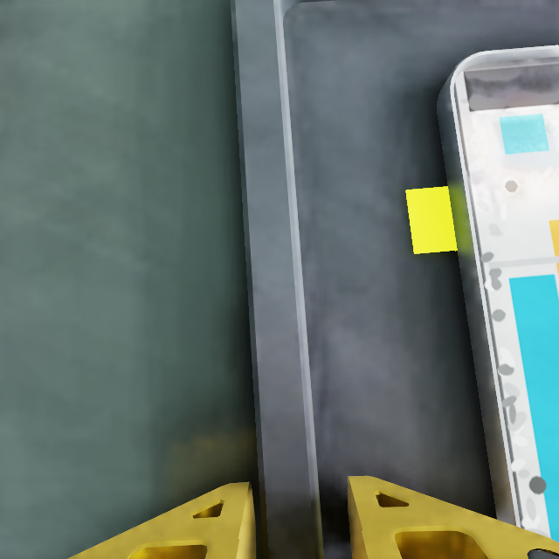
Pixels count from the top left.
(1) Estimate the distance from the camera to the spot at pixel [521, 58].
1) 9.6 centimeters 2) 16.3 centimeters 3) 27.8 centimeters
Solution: 1
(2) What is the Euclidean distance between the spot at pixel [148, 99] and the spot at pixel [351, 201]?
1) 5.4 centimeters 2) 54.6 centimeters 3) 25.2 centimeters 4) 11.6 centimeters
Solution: 1
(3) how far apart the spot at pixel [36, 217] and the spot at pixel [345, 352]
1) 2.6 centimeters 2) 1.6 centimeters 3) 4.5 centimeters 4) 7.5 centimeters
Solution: 4
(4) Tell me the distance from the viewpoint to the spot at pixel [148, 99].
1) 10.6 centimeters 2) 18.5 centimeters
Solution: 1
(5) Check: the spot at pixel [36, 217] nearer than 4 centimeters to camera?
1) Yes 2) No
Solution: 2
